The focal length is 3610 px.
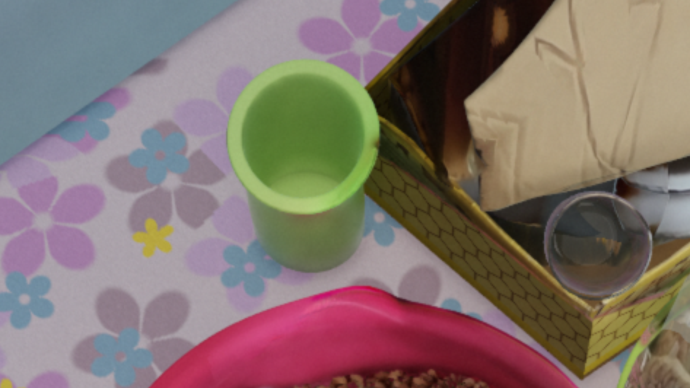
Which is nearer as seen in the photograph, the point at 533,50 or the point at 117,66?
the point at 533,50

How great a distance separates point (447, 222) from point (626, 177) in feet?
0.505

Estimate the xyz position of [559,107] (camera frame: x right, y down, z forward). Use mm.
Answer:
(164, -66, 2756)

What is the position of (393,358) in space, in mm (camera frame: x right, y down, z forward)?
(37, 127, 2791)

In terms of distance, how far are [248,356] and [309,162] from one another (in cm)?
28.3

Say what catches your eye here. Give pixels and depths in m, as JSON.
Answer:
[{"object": "clear drinking glass", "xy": [610, 266], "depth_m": 2.853}, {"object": "bright green plastic container", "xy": [305, 113], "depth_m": 2.905}]

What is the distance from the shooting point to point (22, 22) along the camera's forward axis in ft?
10.381

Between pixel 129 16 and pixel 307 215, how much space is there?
0.524m

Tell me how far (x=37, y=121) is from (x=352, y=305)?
691 mm

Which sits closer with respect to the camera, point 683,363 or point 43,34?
point 683,363

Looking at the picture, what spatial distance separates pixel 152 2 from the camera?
3314mm

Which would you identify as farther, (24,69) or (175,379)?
(24,69)

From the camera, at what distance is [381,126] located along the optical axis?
9.350 ft

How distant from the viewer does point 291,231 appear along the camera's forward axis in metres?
2.876

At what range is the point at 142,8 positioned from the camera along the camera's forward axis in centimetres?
330.9

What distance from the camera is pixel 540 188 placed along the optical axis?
2.776m

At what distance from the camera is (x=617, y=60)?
2.768 metres

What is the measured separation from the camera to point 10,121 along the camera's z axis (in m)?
3.313
